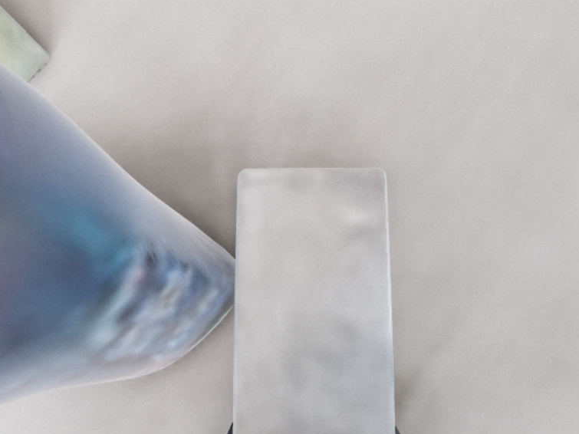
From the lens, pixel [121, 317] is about 114 mm away.
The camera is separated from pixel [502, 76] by 198 mm.
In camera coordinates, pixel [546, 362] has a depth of 174 mm.
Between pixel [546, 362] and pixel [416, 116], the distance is 106 mm.
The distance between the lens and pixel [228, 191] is 194 mm.
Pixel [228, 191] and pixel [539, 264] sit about 122 mm from each other.
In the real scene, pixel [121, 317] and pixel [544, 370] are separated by 150 mm, point to point.
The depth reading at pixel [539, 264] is 182 mm.
